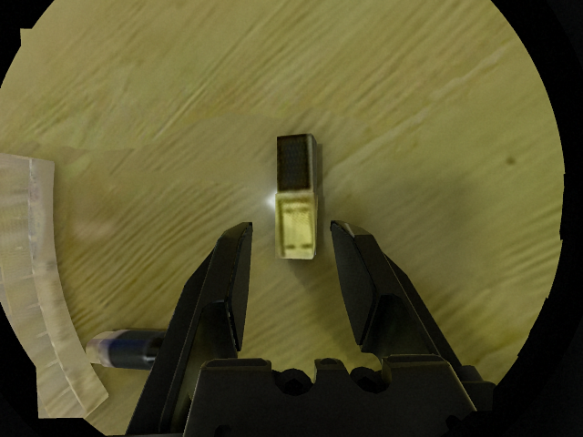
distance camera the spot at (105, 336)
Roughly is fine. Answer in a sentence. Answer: The spot at (105, 336) lies at roughly 17 centimeters from the camera.
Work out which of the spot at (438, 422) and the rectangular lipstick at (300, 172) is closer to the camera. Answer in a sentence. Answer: Of the spot at (438, 422) and the rectangular lipstick at (300, 172), the lower depth value goes to the spot at (438, 422).
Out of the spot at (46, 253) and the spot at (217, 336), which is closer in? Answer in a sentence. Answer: Of the spot at (217, 336) and the spot at (46, 253), the one nearer the lens is the spot at (217, 336).
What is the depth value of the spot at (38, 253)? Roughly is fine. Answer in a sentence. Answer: The spot at (38, 253) appears at a camera distance of 18 centimeters.
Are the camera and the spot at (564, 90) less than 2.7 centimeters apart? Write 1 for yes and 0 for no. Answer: 1
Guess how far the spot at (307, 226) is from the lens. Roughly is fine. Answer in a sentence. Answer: The z-distance from the camera to the spot at (307, 226) is 12 centimeters.
